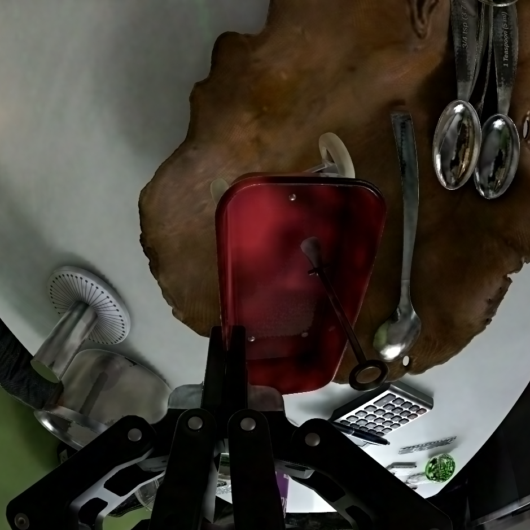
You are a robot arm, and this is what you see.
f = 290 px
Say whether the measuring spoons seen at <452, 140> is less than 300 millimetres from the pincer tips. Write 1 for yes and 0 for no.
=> 1
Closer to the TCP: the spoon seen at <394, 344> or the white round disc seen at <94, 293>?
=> the spoon
